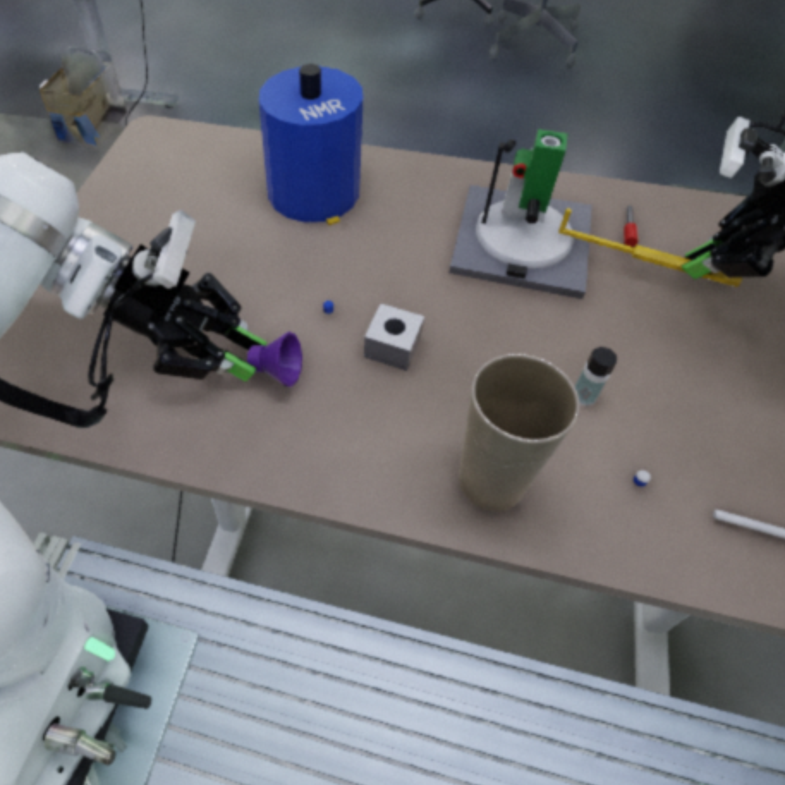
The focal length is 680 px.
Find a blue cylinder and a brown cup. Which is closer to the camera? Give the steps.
Blue cylinder: pixel (299, 160), depth ~ 87.5 cm
Brown cup: pixel (509, 423), depth ~ 67.6 cm
Comparison: 67.6 < 87.5
Closer to the camera: brown cup
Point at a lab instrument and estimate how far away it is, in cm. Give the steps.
Location: (528, 244)
Edges: (516, 286), (546, 130)
Span in pixels = sqrt((546 - 516)**2 + (286 - 130)**2) = 159 px
Actual span ~ 19.1 cm
Distance = focal length * actual span / span in pixels = 680 * 19.1 / 159 = 81.7 cm
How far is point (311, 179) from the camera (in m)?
0.897
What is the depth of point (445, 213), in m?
0.960
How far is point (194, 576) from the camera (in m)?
0.824
